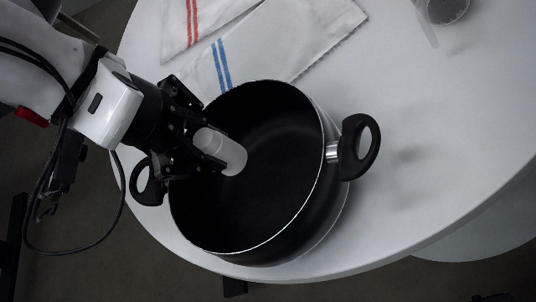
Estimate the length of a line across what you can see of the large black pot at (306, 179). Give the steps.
True span ≈ 25.0 cm
Edges: (199, 249), (301, 90)
Span in pixels = √((301 − 199)² + (249 − 90)²) = 189 px
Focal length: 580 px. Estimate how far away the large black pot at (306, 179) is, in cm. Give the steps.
Depth = focal length × true span / span in pixels = 580 × 25.0 / 189 = 76.7 cm
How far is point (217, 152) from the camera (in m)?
0.698
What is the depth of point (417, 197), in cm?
70.7
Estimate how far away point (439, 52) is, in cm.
77.4
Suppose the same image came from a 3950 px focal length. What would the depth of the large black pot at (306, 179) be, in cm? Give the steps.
Depth = focal length × true span / span in pixels = 3950 × 25.0 / 189 = 522.5 cm
